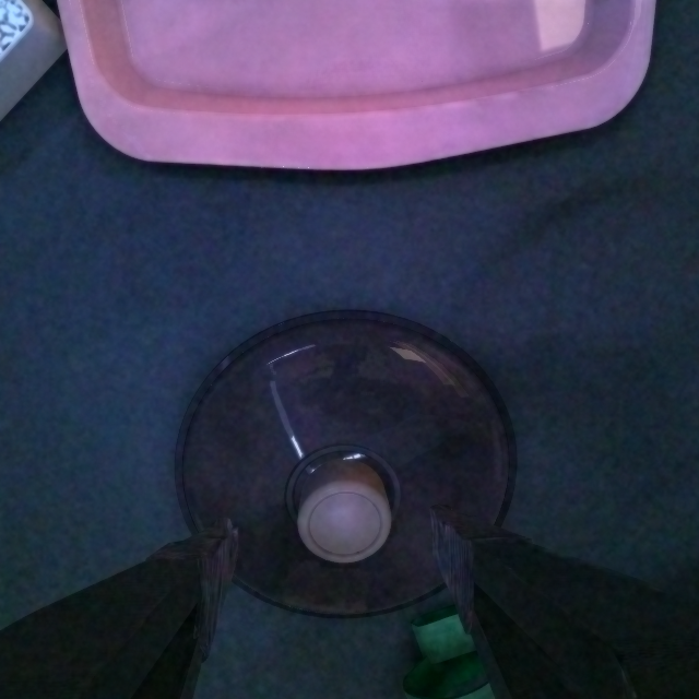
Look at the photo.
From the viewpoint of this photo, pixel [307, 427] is 16.8 cm away.
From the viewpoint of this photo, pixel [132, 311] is 16.9 cm away.
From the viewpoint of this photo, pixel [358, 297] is 17.1 cm away.
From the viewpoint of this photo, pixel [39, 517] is 18.8 cm away.
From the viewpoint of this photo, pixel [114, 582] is 10.3 cm away.
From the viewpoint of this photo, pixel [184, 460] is 17.9 cm away.
